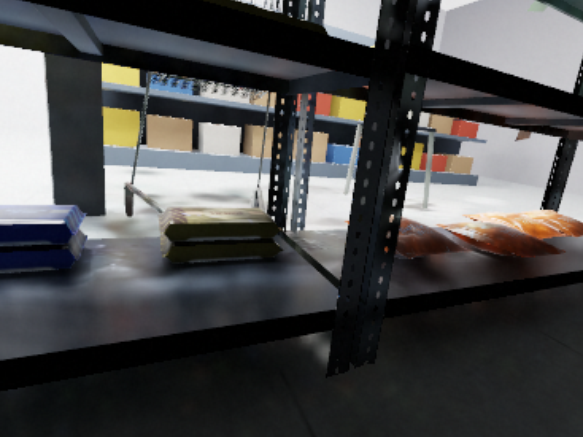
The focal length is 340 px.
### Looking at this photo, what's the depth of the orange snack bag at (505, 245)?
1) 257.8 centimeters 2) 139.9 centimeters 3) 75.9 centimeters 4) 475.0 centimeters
3) 75.9 centimeters

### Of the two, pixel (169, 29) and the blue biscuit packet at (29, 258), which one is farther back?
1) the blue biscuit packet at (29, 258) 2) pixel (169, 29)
1) the blue biscuit packet at (29, 258)

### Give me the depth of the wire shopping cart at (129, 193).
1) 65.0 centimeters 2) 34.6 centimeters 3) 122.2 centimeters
3) 122.2 centimeters

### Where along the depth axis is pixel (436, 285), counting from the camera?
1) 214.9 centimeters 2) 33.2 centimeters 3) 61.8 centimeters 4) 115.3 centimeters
3) 61.8 centimeters

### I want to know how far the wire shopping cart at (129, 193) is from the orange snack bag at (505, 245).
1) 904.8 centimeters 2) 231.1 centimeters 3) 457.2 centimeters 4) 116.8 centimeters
4) 116.8 centimeters

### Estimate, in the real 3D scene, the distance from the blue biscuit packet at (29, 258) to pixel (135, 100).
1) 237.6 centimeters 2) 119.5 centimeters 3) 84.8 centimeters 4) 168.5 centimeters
1) 237.6 centimeters

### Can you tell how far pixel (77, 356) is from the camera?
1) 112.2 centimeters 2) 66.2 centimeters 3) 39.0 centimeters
3) 39.0 centimeters

